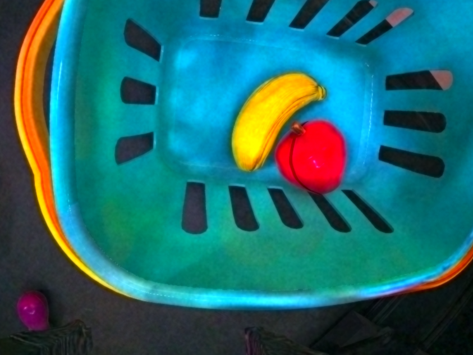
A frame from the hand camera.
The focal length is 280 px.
Which is nearer to the fingers' tips: the purple eggplant or the red fruit at column 324, row 151?
The red fruit.
Align with the yellow banana at column 248, row 136: left or right?
Right.
To center the gripper on the point at column 415, row 194, go left or right?
Right.
Is it a move to the right to line the TCP up with the point at column 309, row 290?
Yep.
Along the line the hand is pointing, how far ahead of the fingertips does the yellow banana at column 248, row 136 lie in inches?
4.7 inches.
